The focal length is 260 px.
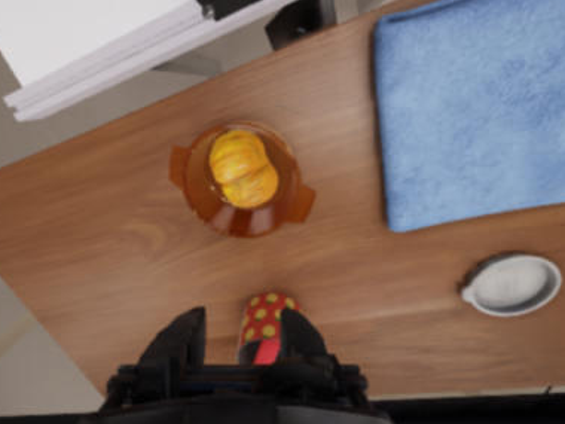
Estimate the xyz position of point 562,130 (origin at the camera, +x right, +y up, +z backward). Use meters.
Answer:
(0.174, 0.053, -0.187)

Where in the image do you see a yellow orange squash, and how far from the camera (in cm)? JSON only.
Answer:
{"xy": [246, 174], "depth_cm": 18.4}

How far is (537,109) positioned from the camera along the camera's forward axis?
0.182m

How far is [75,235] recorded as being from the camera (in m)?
0.248

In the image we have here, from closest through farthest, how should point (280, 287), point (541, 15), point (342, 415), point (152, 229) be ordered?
point (342, 415)
point (541, 15)
point (152, 229)
point (280, 287)

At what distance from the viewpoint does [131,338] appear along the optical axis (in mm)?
315

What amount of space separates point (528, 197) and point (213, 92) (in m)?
0.237

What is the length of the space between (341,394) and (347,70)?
0.186m

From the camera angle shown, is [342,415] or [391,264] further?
[391,264]

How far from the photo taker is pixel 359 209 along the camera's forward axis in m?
0.228

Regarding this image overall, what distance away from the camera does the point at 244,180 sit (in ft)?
0.621

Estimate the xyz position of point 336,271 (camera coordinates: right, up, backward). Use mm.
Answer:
(48, -56, -258)

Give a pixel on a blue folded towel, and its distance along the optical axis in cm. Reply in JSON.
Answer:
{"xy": [553, 31], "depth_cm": 16.3}

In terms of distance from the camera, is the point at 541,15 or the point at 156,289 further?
the point at 156,289

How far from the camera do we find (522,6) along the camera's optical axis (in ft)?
0.516

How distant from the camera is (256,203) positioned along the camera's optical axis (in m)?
0.205

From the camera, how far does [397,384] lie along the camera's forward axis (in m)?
0.327

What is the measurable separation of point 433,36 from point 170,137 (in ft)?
0.631

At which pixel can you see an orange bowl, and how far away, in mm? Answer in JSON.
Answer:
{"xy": [281, 207], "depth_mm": 203}

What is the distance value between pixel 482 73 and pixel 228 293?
0.890ft
